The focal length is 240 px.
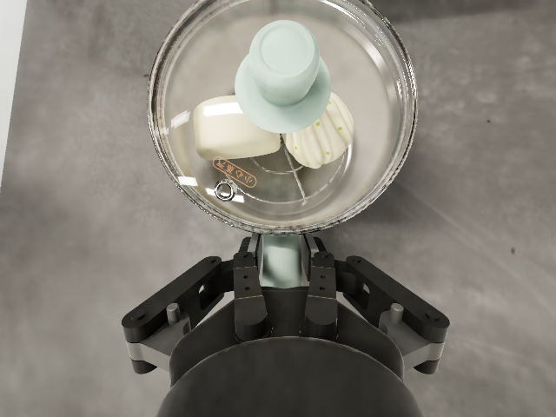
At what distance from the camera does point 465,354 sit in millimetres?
224

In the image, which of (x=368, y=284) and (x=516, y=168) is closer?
(x=368, y=284)

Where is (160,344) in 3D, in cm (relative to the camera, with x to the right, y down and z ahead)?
(-4.6, 5.3, 9.4)

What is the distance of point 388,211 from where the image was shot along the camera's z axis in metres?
0.231

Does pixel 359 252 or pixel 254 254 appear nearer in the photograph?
pixel 254 254

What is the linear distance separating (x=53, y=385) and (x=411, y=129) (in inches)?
14.52

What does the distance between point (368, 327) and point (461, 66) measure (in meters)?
0.275

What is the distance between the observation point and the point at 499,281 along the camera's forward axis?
227mm

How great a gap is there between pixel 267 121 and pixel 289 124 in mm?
12

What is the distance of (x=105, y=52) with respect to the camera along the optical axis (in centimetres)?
24.1

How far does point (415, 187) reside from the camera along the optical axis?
0.232 meters

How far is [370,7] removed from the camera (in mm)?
141

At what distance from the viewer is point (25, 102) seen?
0.786ft

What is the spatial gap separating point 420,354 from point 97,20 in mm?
373

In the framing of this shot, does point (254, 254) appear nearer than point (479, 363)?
Yes

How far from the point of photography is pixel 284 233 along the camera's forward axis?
0.134 metres

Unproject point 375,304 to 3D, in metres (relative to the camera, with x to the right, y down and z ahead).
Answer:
(0.049, 0.048, 0.120)

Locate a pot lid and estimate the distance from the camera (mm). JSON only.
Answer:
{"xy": [250, 148], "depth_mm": 125}
